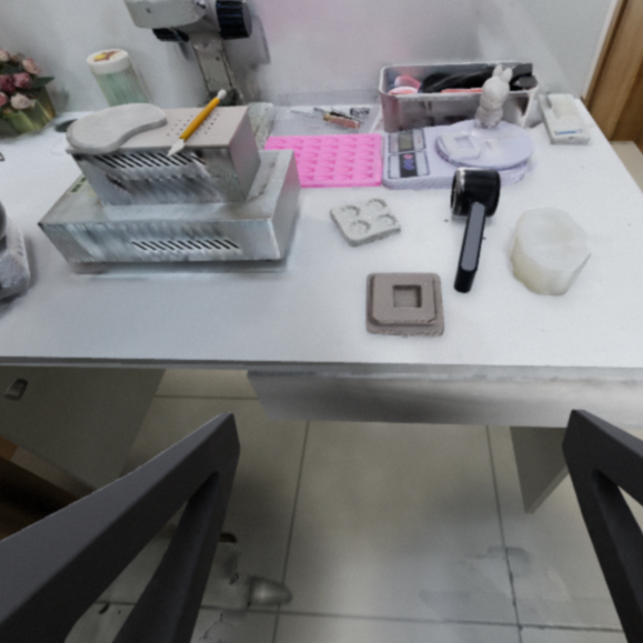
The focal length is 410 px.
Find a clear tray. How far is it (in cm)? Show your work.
Location: (309, 126)
Endpoints: (266, 114), (379, 110)
Apparent size = √((379 − 266)² + (114 − 110)²) = 113 px
True size ≈ 19.2 cm
Depth = focal length × true size ÷ apparent size = 410 × 19.2 ÷ 113 = 69.7 cm
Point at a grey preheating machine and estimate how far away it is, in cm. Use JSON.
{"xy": [239, 181], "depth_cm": 43.2}
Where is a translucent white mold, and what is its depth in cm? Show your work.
Location: (550, 271)
Endpoints: (515, 231), (581, 269)
Apparent size = √((581 − 515)² + (269 − 231)²) = 76 px
True size ≈ 8.1 cm
Depth = focal length × true size ÷ apparent size = 410 × 8.1 ÷ 76 = 43.7 cm
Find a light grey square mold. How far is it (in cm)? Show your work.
Location: (351, 223)
Endpoints: (337, 229), (392, 213)
Apparent size = √((392 − 337)² + (229 − 213)²) = 57 px
True size ≈ 7.4 cm
Depth = focal length × true size ÷ apparent size = 410 × 7.4 ÷ 57 = 53.2 cm
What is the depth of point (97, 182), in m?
0.437
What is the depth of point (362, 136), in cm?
67.9
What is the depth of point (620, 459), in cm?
8.6
